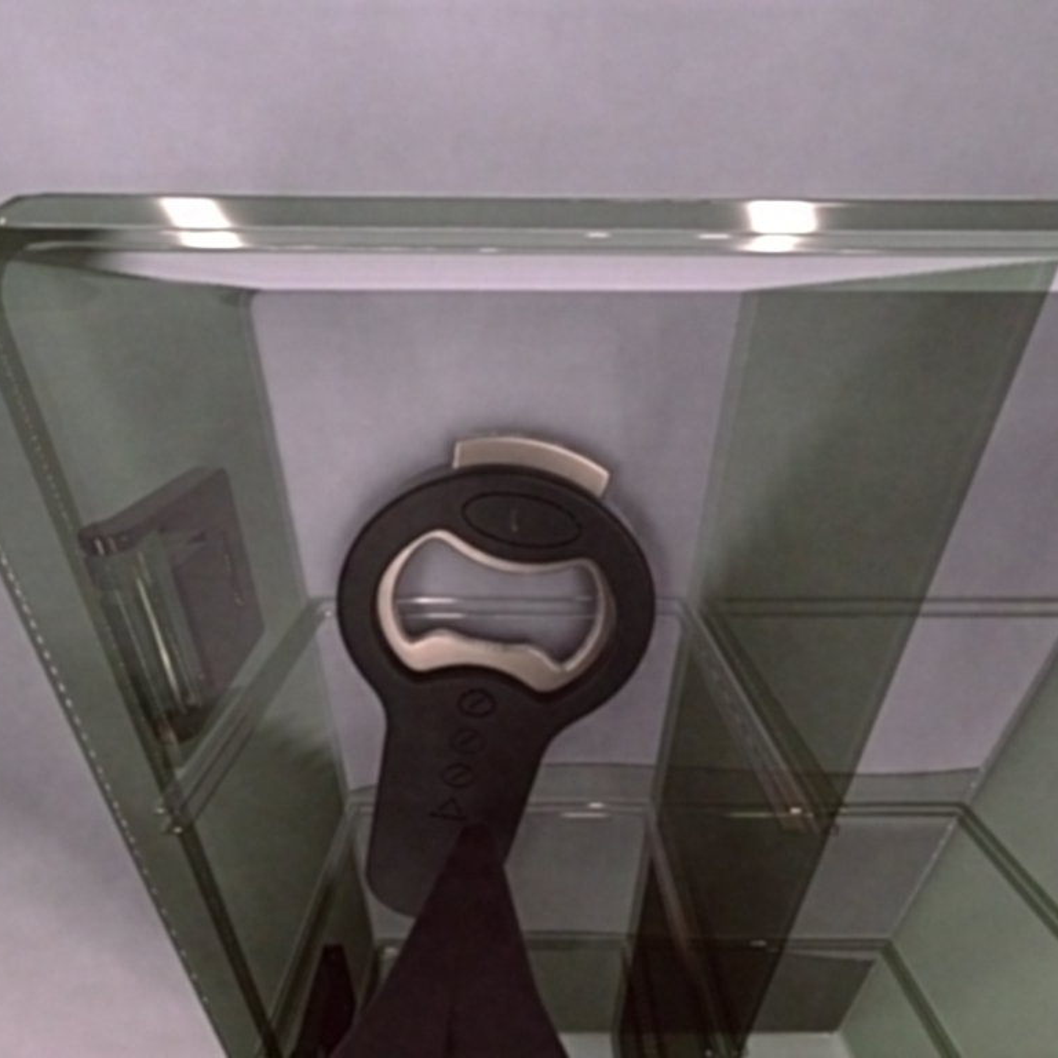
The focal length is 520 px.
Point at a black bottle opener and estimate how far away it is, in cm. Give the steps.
Position in the image: (444, 723)
Opposite edges: (337, 580), (562, 731)
Span in the image = √((562 − 337)² + (731 − 580)²) = 271 px
Physical span ≈ 4.1 cm
Distance from the camera = focal length × physical span ÷ span in the image = 520 × 4.1 ÷ 271 = 7.9 cm
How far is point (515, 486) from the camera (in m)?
0.064
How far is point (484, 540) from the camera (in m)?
0.067
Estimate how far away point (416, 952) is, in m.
0.054
